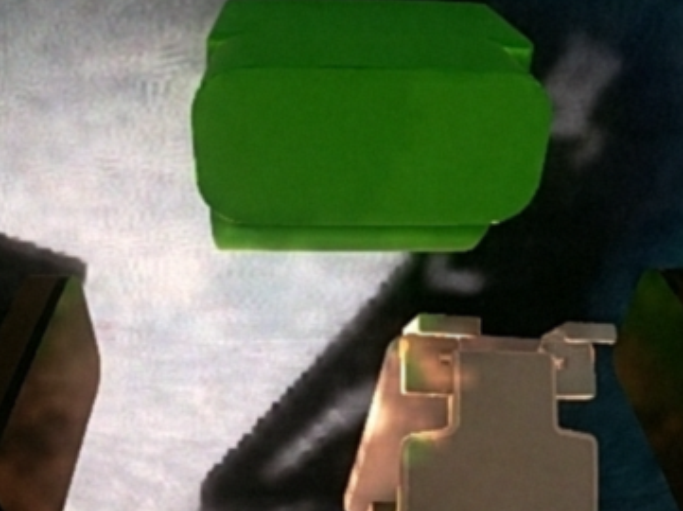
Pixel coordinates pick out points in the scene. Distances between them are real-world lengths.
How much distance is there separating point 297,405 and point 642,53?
6.53 inches

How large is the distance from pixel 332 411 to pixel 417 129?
15.0 centimetres

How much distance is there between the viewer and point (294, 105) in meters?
0.097

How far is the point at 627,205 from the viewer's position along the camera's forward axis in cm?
18.2

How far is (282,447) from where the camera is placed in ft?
0.786

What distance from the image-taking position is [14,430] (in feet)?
0.195

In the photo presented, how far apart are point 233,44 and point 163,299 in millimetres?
109

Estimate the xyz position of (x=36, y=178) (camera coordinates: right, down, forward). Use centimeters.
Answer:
(-8.9, -2.1, 16.4)

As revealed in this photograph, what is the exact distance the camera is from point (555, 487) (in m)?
0.178

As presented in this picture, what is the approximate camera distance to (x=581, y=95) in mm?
160

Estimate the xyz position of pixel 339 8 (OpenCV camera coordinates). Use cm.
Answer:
(0.0, -5.5, 13.0)

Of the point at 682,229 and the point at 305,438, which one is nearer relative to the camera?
the point at 682,229

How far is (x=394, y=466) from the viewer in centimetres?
23.8

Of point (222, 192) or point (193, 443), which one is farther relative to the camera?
point (193, 443)

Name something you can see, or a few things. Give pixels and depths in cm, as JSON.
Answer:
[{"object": "stand", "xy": [445, 409], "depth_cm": 21.9}, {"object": "green toy block", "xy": [456, 140], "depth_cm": 10.3}]

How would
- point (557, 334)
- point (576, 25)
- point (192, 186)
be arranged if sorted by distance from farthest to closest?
point (557, 334) → point (192, 186) → point (576, 25)

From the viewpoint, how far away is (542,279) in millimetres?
197

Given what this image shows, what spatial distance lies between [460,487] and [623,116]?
118mm
